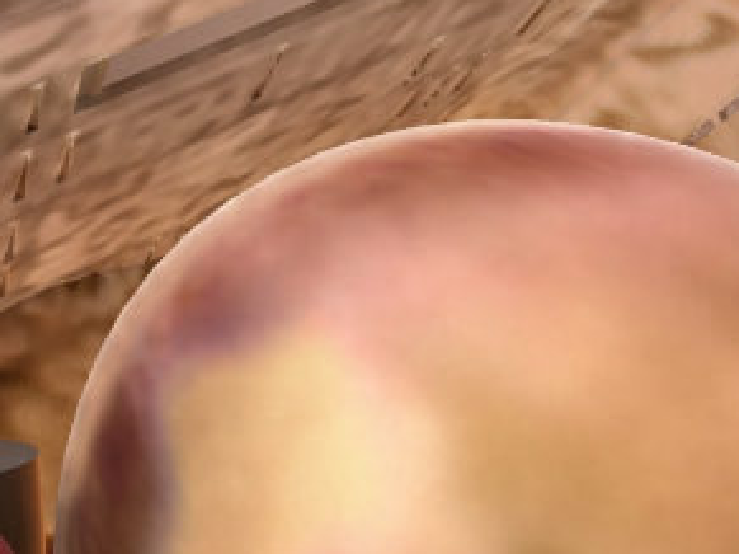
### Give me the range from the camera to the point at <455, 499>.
96 mm

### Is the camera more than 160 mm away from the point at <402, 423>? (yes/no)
no

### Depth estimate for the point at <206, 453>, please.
102 mm

